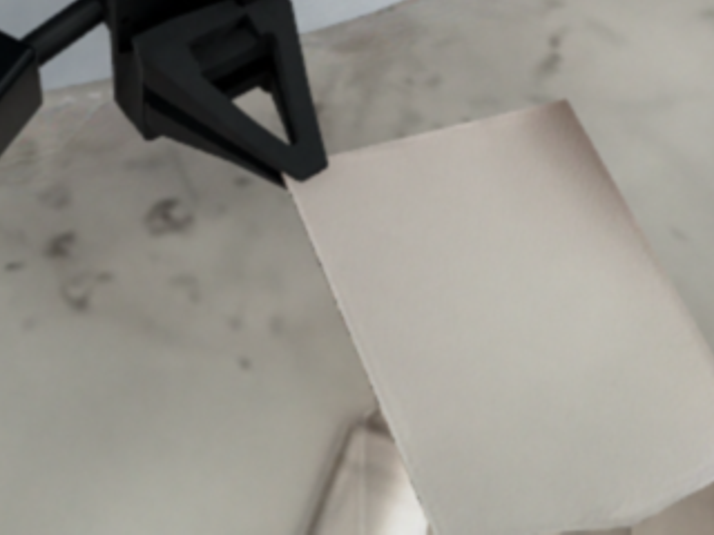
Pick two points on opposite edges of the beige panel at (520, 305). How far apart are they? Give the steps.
True size ≈ 18.1 cm
Edge pixels: (446, 127), (614, 528)
Size in pixels = √((614 − 446)² + (528 − 127)²) = 435 px
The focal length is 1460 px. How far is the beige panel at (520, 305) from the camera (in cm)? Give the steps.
Distance = focal length × true size ÷ size in pixels = 1460 × 18.1 ÷ 435 = 60.7 cm
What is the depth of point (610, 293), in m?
0.601
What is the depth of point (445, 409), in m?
0.561
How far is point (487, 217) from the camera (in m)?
0.606
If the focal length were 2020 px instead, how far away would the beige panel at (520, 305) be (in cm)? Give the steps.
Distance = focal length × true size ÷ size in pixels = 2020 × 18.1 ÷ 435 = 84.1 cm
